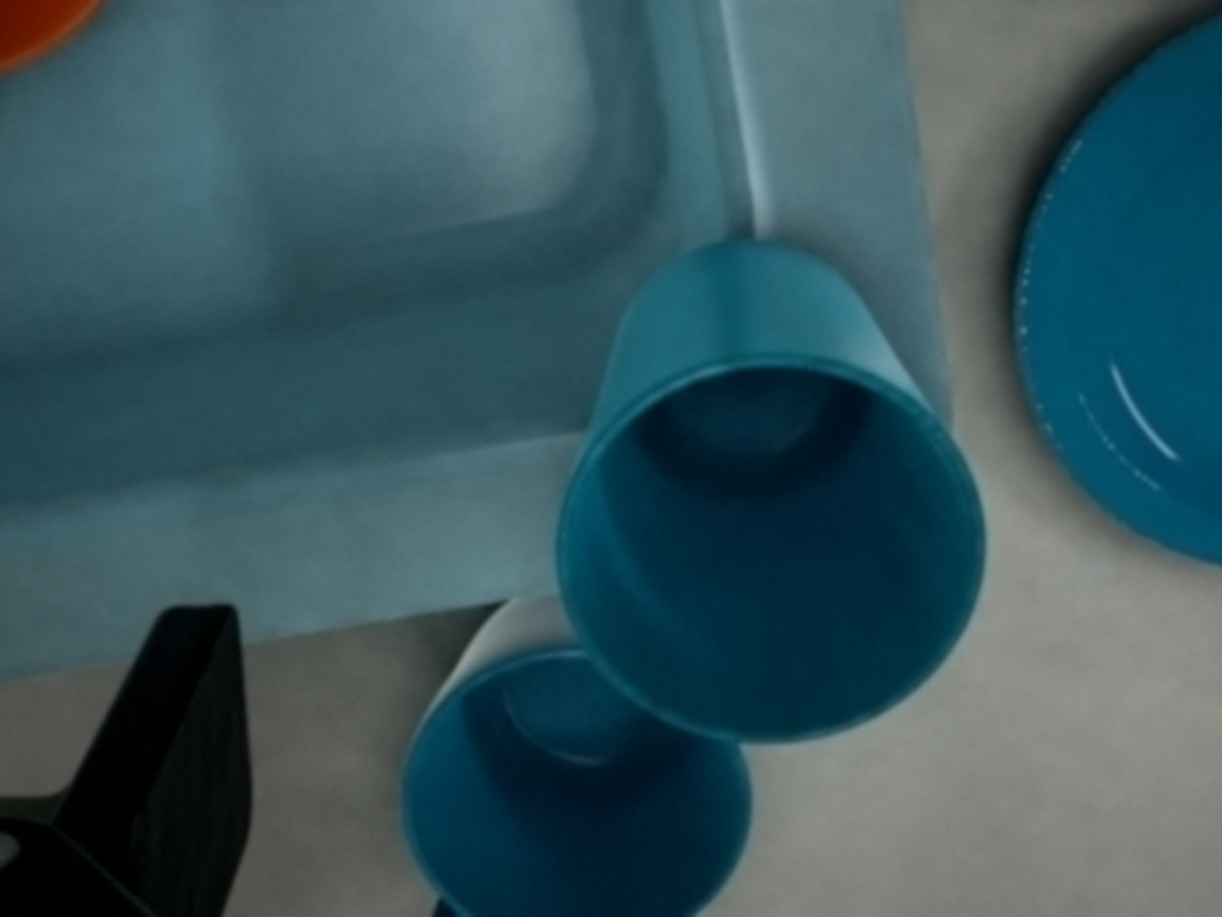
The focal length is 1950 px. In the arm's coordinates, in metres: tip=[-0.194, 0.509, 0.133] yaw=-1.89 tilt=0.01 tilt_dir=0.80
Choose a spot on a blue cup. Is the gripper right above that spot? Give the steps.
Blue cup: pixel (737, 459)
Spot straight below the gripper: (712, 409)
Error right in the picture ≈ 0.003 m
Error up in the picture ≈ -0.006 m
Picture right, in the arm's axes = (cos(yaw), sin(yaw)) = (cos(-1.89), sin(-1.89)) = (-0.314, -0.949)
Picture up, in the arm's axes = (-sin(yaw), cos(yaw)) = (0.949, -0.314)
Move = error right · picture right + error up · picture up = 0.003 · (-0.314, -0.949) + (-0.006) · (0.949, -0.314) = (-0.007, -0.001) m
Goal = tip + move = (-0.194, 0.509) + (-0.007, -0.001) = (-0.201, 0.508) m
Length of the move = √((-0.007)² + (-0.001)²) = 0.007 m
Lined up (within 0.02 m)? 0.007 < 0.02, so yes
